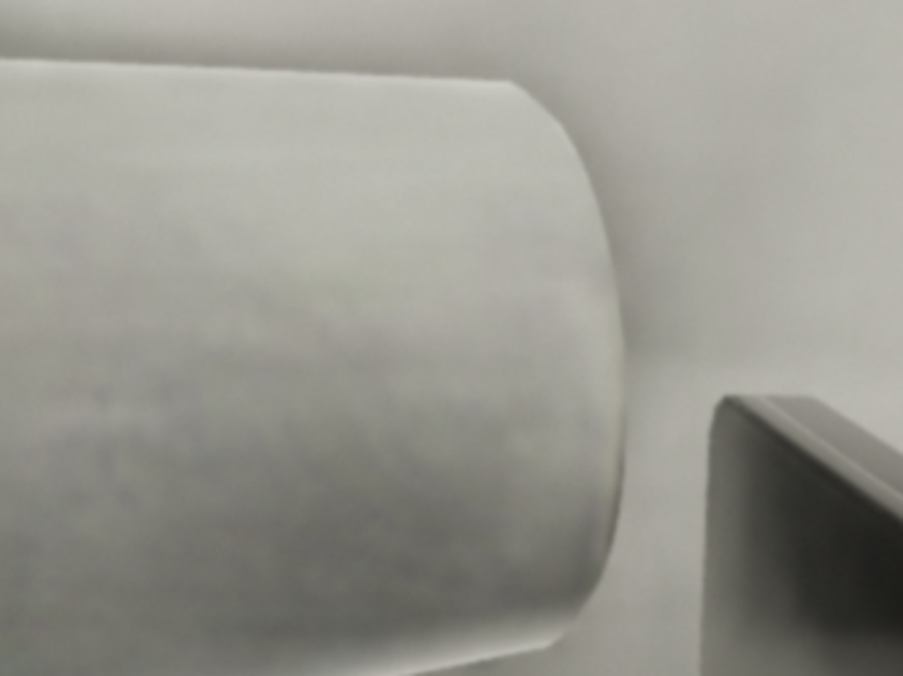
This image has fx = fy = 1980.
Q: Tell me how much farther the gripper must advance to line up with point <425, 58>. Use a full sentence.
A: Along where the gripper points, the separation between its tips and point <425, 58> is 0.02 meters.
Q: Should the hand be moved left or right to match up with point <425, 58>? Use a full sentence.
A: Relative to my fingers, point <425, 58> is on my right.
